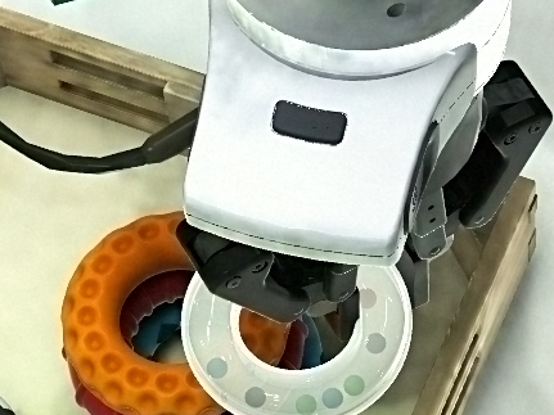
The clear ring near [355, 369] sits 88.9 cm from the camera.
Measured from the camera, the orange ring near [106, 346] is 95.2 cm away.
In camera coordinates, pixel [487, 330] has a depth of 100.8 cm.
In this image, the depth of pixel [266, 212] is roughly 70.9 cm.
Between pixel [422, 10] and pixel [142, 32], the one more in the foreground is pixel [422, 10].
The distance between the lens and pixel [444, 348] is 97.1 cm.
The segment joining the clear ring near [355, 369] and pixel [134, 54] has a length of 21.9 cm.
